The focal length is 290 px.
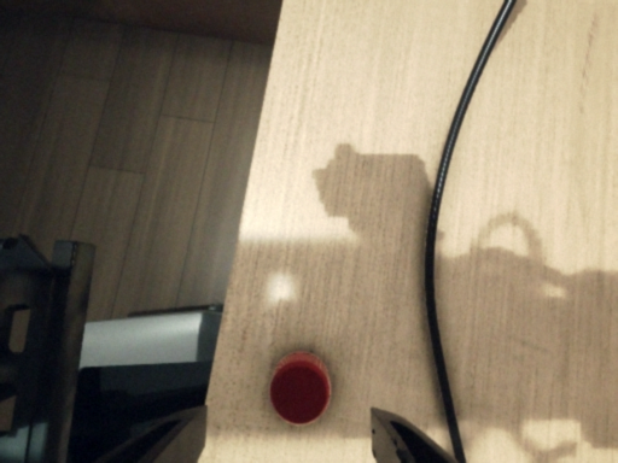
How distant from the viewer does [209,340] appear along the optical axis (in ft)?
2.083

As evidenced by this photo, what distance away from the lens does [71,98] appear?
0.986m

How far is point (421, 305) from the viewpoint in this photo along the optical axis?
16.0 centimetres

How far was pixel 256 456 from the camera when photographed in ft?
0.495

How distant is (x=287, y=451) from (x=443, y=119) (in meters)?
0.206

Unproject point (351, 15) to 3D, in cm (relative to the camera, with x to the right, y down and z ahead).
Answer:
(2.7, -13.8, 18.3)

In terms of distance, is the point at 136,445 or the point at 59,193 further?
the point at 59,193

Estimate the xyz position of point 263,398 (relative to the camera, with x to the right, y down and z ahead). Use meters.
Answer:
(-0.024, 0.090, 0.154)

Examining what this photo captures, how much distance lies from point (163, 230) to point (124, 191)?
0.621ft

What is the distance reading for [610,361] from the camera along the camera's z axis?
15.5 cm

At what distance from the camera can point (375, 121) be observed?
174 millimetres

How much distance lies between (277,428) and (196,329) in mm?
551

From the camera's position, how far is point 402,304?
16.0 centimetres

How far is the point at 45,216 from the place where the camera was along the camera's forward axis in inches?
36.80

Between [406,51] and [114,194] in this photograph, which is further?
[114,194]

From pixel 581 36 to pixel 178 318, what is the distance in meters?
0.732

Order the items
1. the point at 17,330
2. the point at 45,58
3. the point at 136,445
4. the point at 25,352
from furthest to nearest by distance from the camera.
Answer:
1. the point at 45,58
2. the point at 17,330
3. the point at 25,352
4. the point at 136,445
